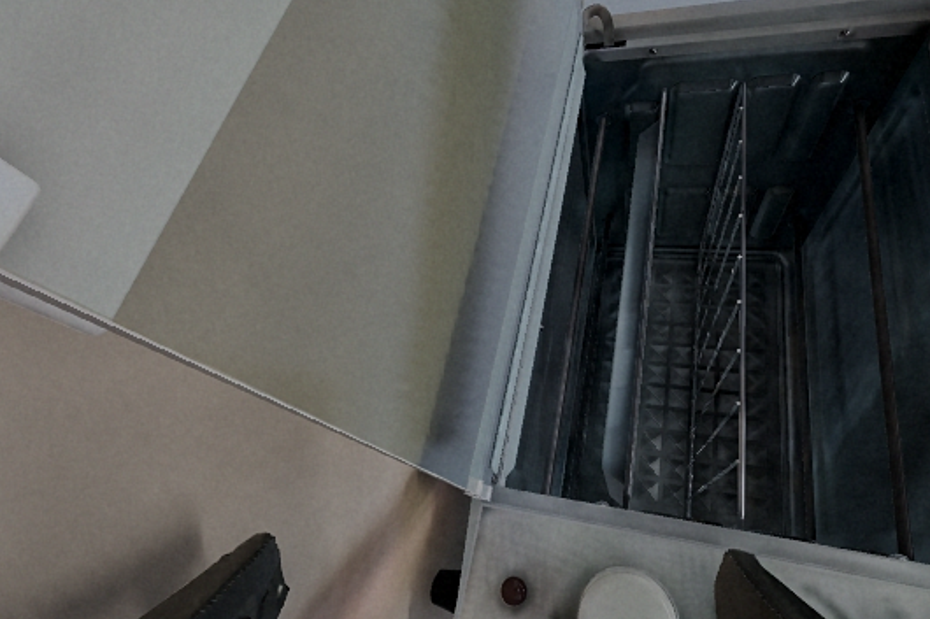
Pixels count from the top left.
Quick check: the wire rack at (743,213) or point (597,199), which is closer to the claw?
Answer: the wire rack at (743,213)
left or right of the jaws: point (825,423)
Answer: right
